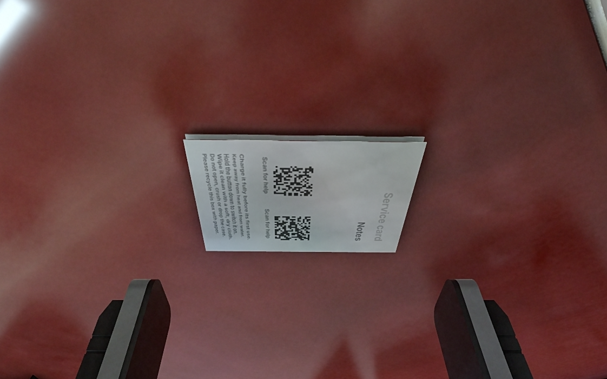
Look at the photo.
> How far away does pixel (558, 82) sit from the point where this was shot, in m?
The camera is 0.11 m from pixel (558, 82).
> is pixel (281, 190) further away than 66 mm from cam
Yes
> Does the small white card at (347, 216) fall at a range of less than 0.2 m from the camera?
Yes
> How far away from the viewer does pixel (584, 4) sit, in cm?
Somewhere near 10 cm.
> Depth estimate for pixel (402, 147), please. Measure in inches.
I'd say 5 in.
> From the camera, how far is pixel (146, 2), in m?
0.10 m.
